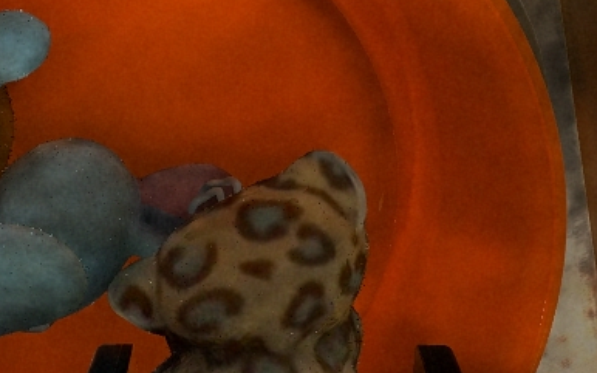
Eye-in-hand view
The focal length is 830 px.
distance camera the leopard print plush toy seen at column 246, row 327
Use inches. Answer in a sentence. The camera is separated from the leopard print plush toy seen at column 246, row 327 by 5.2 inches.
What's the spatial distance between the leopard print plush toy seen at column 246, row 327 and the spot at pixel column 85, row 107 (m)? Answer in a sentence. Measured in 3D, the distance from the leopard print plush toy seen at column 246, row 327 to the spot at pixel column 85, row 107 is 0.054 metres.
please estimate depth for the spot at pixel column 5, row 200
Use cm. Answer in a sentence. Seen from the camera, the spot at pixel column 5, row 200 lies at a depth of 13.7 centimetres.
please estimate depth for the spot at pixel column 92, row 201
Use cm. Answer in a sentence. The spot at pixel column 92, row 201 lies at roughly 14.0 centimetres from the camera.
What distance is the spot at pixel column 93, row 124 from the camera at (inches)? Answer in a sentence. Seen from the camera, the spot at pixel column 93, row 124 lies at a depth of 6.2 inches.
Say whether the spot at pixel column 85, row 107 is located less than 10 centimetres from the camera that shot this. nope
